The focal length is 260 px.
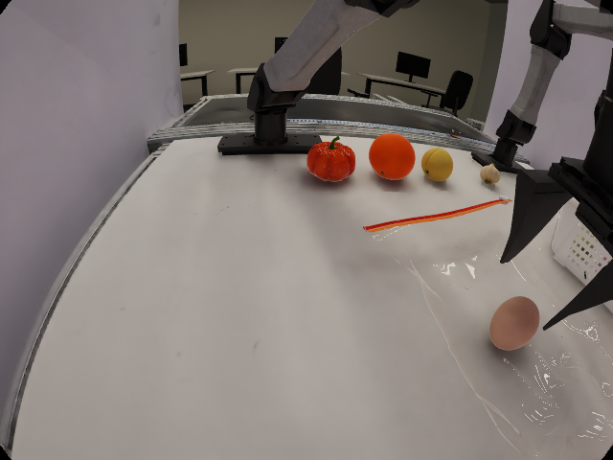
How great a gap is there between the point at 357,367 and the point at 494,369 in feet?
0.416

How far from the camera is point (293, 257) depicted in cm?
25.7

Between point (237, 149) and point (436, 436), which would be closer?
point (436, 436)

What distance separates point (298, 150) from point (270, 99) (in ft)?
0.388

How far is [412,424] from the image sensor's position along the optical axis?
13.2 centimetres

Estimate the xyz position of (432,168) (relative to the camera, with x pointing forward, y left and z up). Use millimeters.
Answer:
(395, -215, 105)

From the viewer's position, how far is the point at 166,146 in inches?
20.76

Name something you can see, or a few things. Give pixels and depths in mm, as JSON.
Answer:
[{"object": "clear zip top bag", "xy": [465, 246], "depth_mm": 265}, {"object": "yellow round fruit", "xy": [437, 164], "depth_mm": 387}, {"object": "pinkish egg", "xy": [515, 319], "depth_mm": 152}, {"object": "orange round fruit", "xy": [382, 157], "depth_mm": 367}, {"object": "red-orange pumpkin", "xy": [340, 165], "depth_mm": 355}]

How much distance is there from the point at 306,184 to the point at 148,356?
11.77 inches

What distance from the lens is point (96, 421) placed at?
0.344 feet

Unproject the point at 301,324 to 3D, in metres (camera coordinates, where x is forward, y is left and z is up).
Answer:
(0.198, 0.004, -0.076)

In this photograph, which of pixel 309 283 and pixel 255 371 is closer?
pixel 255 371

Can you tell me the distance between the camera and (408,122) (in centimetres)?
78.5

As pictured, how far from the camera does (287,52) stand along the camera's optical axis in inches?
11.77

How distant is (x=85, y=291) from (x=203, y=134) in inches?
18.28

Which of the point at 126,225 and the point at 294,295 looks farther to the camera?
the point at 126,225

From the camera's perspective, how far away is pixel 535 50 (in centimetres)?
31.2

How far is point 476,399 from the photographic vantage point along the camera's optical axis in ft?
0.460
